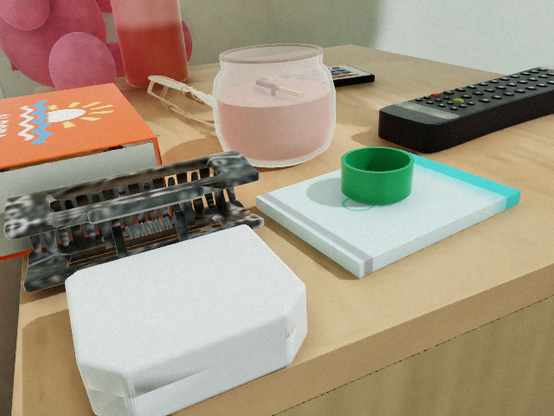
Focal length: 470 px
What's the distance to the black marbled hair clip seen at column 50, row 261 from the camera position? Answer in inches. 6.8
Please tell me the depth of the orange box seen at column 33, row 126 as seen from the camera. Answer in inches. 8.4
Find the distance between the spot at column 199, row 360 and the camera. Answer in inches. 4.4
Say how far the black tv remote seen at column 492, row 106 is from the black marbled hair clip seen at column 50, row 261. Answer in inches. 9.6
So how far away from us is the small white case seen at column 127, row 314 in this picture? Answer in inches. 4.7
Estimate how far from the lens the black tv remote seen at column 492, row 106 is. Answer in inches. 10.7
So how far away from us is the pink candle seen at column 267, row 126 in this picture? Answer in inches. 9.1
Guess how far the green bottle cap seen at column 381, row 172 is from the lens. Answer in inches. 7.3
